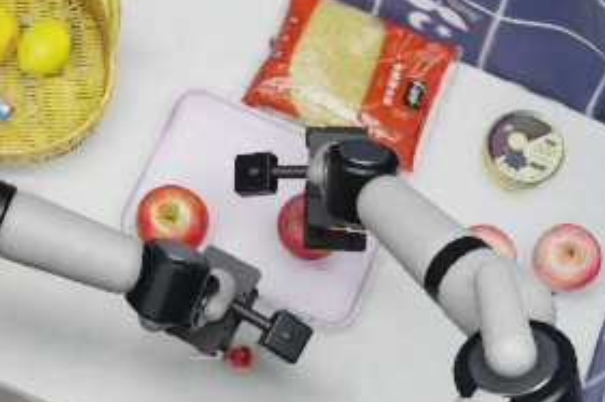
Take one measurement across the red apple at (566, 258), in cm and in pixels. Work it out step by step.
Actual span ≈ 7.7 cm
Edges: (542, 234), (589, 281)
Apparent span = √((589 - 542)² + (281 - 234)²) = 66 px
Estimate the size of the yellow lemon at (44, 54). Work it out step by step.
Actual span ≈ 6.6 cm
Edges: (44, 19), (44, 75)
Apparent span = 75 - 19 = 56 px
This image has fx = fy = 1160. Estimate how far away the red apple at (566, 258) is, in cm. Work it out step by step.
Depth = focal length · actual span / apparent span = 1160 · 7.7 / 66 = 135.3 cm
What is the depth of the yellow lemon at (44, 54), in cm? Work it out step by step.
Depth = focal length · actual span / apparent span = 1160 · 6.6 / 56 = 136.7 cm
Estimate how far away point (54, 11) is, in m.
1.433
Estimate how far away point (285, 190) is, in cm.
140.8
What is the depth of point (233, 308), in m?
1.162
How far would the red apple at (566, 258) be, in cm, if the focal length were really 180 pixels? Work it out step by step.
Depth = focal length · actual span / apparent span = 180 · 7.7 / 66 = 21.0 cm
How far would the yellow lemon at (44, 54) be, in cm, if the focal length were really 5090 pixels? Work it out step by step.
Depth = focal length · actual span / apparent span = 5090 · 6.6 / 56 = 599.9 cm
